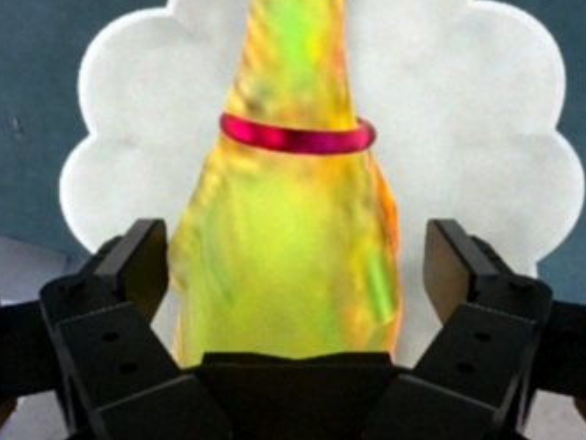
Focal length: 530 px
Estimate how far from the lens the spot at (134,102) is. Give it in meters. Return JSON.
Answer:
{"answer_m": 0.174}
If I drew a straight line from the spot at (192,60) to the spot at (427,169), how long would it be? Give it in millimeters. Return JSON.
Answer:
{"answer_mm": 91}
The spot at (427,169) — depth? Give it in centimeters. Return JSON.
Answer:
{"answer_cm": 19.2}
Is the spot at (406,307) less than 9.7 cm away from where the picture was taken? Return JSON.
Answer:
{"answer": false}
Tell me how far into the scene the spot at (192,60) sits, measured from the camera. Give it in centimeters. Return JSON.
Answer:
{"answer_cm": 17.2}
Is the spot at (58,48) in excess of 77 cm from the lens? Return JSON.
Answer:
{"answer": false}
